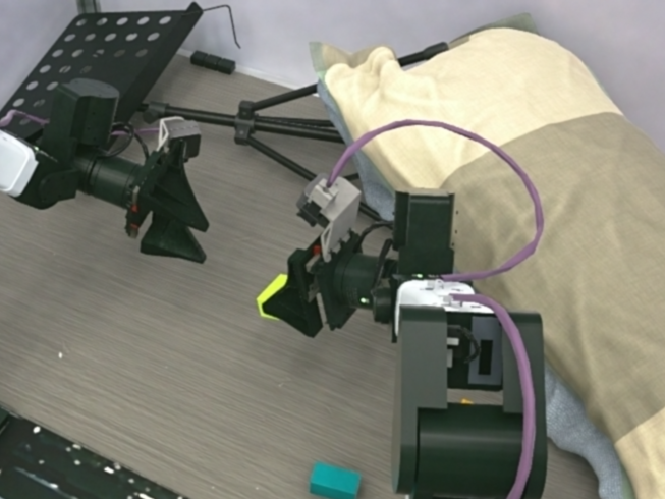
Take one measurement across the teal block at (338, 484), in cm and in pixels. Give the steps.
True span ≈ 5.1 cm
Edges: (311, 477), (357, 489)
Apparent span = √((357 − 311)² + (489 − 477)²) = 48 px
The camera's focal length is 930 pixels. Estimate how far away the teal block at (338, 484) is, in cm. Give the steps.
Depth = focal length × true span / apparent span = 930 × 5.1 / 48 = 98.8 cm
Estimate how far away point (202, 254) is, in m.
1.08
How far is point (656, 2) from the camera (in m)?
1.14
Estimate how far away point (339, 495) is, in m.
1.01
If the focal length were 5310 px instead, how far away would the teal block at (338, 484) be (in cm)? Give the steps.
Depth = focal length × true span / apparent span = 5310 × 5.1 / 48 = 564.2 cm
